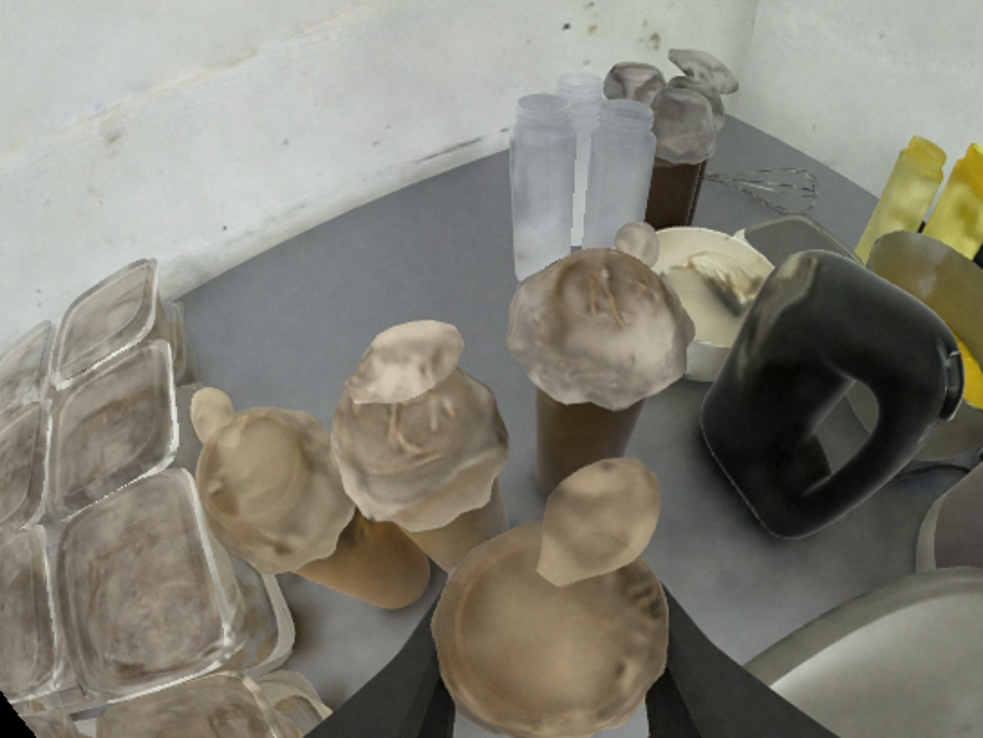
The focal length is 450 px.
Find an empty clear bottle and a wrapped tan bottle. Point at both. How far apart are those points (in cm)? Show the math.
Empty clear bottle: pixel (611, 149), depth: about 32.6 cm
Wrapped tan bottle: pixel (535, 653), depth: about 7.1 cm
Offset across the image: about 20.0 cm
Depth offset = 32.6 - 7.1 = 25.5 cm
Total distance = sqrt(offset across the image^2 + depth offset^2) = sqrt(20.0^2 + 25.5^2) = 32.4 cm
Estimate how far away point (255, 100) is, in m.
0.39
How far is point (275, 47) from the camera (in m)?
0.36
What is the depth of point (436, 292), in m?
0.44
